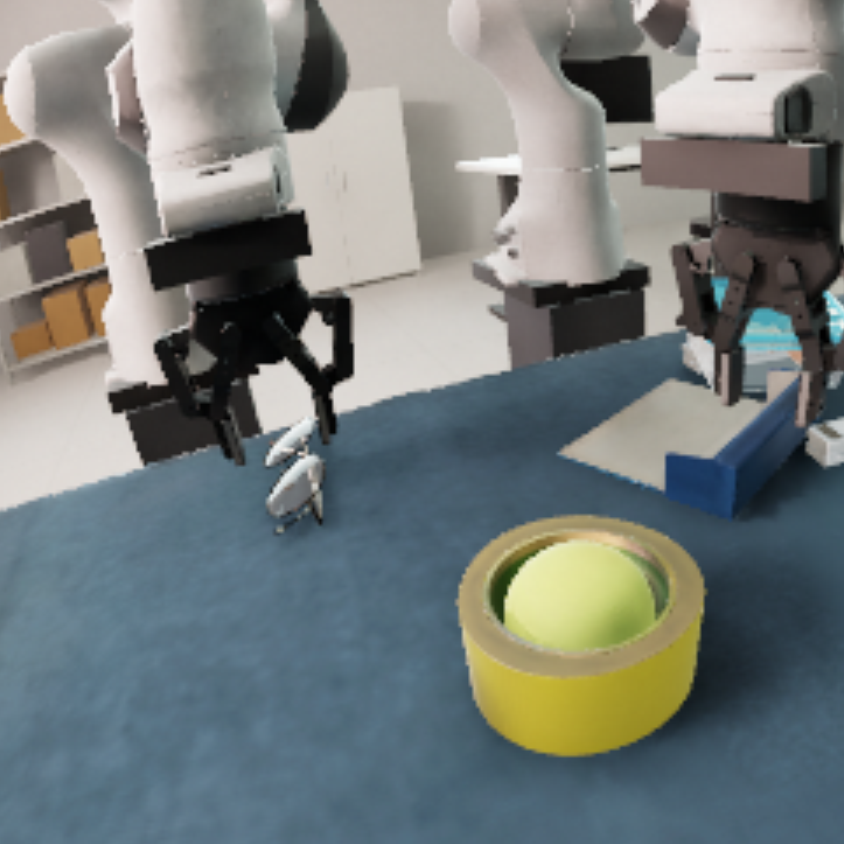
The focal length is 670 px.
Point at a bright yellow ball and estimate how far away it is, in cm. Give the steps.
Location: (569, 607)
Edge pixels: (508, 597), (650, 597)
Size in the image = 650 - 508 = 142 px
Real size ~ 5.7 cm
Distance from the camera = focal length * real size / size in the image = 670 * 5.7 / 142 = 26.9 cm
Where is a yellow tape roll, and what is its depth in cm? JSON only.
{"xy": [537, 695], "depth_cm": 23.7}
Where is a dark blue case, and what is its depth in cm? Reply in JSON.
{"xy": [691, 443], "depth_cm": 46.2}
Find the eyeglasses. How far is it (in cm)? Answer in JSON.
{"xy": [306, 478], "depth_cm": 43.1}
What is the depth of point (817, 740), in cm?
23.9
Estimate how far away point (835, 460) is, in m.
0.42
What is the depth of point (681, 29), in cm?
33.3
